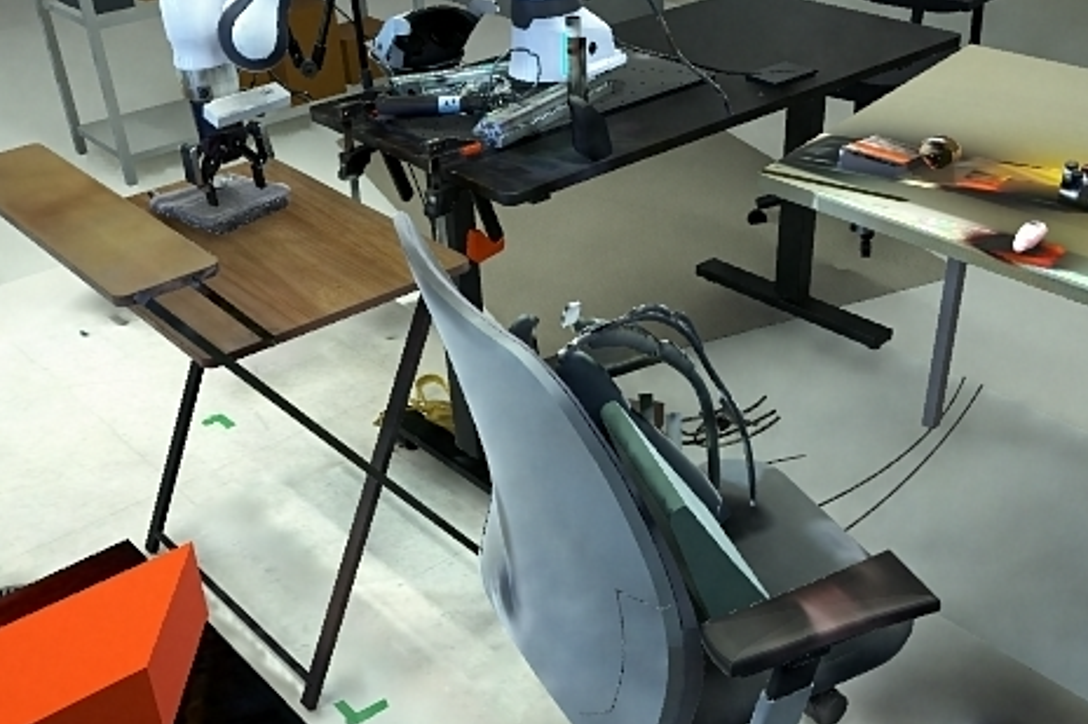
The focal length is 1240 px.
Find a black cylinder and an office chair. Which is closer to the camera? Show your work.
Black cylinder: pixel (434, 101), depth ≈ 212.3 cm
Office chair: pixel (563, 598), depth ≈ 142.5 cm
Comparison: 142.5 < 212.3
Closer: office chair
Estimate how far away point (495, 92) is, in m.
2.192
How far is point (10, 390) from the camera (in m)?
3.025
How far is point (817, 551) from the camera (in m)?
1.664
